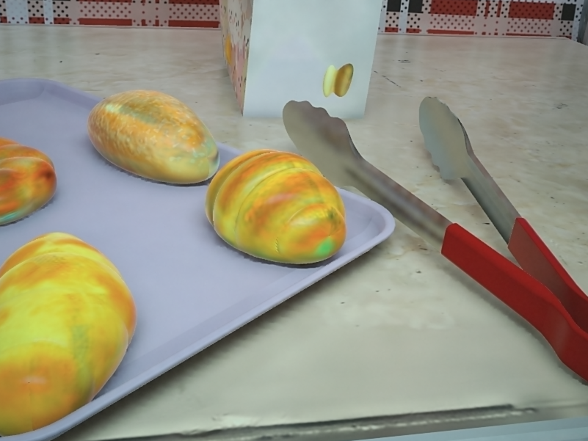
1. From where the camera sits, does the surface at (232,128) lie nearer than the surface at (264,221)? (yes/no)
No.
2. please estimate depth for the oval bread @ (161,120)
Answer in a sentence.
The range from the camera to the oval bread @ (161,120) is 44.7 centimetres.
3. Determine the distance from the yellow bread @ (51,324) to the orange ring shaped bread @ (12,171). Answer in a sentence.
Measured in 3D, the distance from the yellow bread @ (51,324) to the orange ring shaped bread @ (12,171) is 17.3 centimetres.
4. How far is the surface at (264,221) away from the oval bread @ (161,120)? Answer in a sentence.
Between the surface at (264,221) and the oval bread @ (161,120), the distance is 12.6 centimetres.
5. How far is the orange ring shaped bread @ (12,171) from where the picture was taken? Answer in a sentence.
Relative to the camera, the orange ring shaped bread @ (12,171) sits at a depth of 40.3 centimetres.
